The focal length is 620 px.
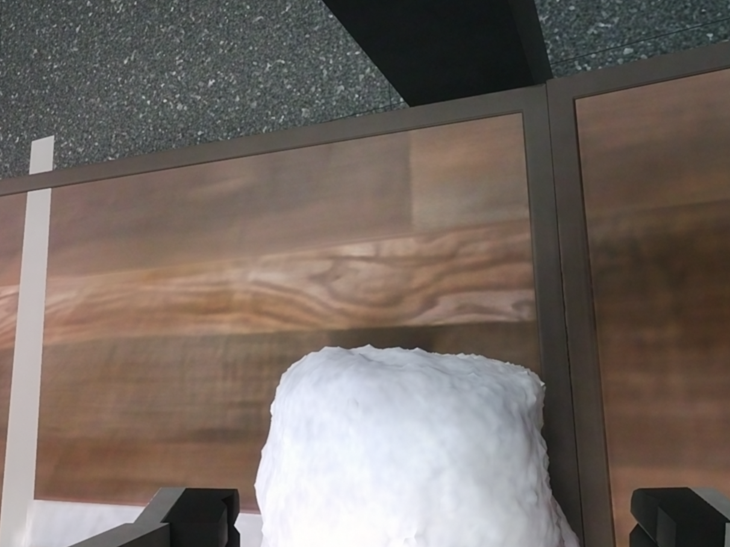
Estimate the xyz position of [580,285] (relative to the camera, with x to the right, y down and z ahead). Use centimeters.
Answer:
(8.6, 0.5, 24.7)

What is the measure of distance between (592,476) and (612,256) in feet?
0.28

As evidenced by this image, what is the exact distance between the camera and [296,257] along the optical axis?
301mm

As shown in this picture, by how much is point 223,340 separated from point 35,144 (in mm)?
192

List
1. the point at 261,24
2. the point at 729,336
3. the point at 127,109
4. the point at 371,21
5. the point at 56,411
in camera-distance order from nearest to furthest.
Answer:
the point at 729,336 < the point at 56,411 < the point at 371,21 < the point at 261,24 < the point at 127,109

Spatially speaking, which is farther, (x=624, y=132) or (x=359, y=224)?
(x=359, y=224)

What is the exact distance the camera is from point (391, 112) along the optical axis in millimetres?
291

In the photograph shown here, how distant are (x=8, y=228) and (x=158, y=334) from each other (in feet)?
0.46

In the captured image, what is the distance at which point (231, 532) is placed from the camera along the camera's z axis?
11.9 cm

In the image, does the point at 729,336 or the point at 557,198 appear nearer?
the point at 729,336

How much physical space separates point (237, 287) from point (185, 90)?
3.552 ft

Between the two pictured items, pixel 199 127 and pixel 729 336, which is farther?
pixel 199 127

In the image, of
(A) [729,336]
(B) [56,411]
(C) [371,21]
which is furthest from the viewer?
(C) [371,21]

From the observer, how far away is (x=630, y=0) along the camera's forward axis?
95.1 cm

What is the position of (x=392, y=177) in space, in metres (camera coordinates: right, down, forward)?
(0.013, -0.045, 0.287)

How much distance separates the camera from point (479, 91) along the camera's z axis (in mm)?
679

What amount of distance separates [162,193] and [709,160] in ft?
0.87

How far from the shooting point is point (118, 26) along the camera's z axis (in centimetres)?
137.9

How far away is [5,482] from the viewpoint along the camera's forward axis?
0.35 meters

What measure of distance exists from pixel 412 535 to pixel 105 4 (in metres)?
1.54

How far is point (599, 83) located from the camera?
255mm

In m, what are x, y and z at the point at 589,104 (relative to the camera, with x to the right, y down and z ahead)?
(0.094, -0.070, 0.256)

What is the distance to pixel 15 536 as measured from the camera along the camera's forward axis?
1.131 feet
